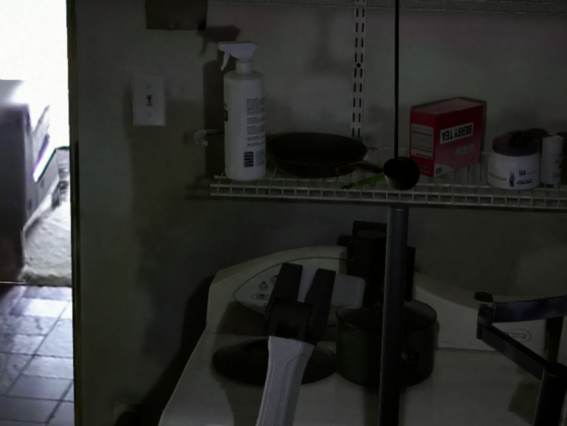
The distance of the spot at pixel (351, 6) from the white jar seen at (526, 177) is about 1.6 feet.
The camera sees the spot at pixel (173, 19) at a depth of 14.7 feet.
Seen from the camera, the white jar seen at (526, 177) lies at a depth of 13.8 feet.
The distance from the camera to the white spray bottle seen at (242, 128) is 13.8 feet.
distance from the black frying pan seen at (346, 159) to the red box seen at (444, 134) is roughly 0.7 feet
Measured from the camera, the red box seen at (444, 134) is 14.0 feet away.
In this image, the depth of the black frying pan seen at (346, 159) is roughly 14.4 feet.
